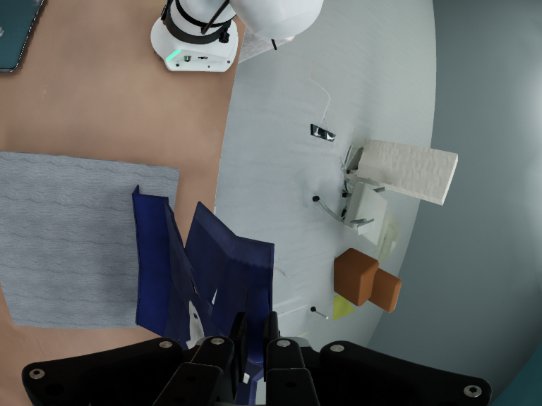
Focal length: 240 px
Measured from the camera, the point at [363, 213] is 172.3 centimetres away.
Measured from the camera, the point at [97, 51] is 36.0 centimetres away.
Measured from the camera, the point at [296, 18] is 20.9 centimetres away.
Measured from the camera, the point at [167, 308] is 43.6 centimetres away.
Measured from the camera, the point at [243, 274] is 13.3 centimetres away.
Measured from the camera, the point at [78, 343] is 47.9 centimetres away.
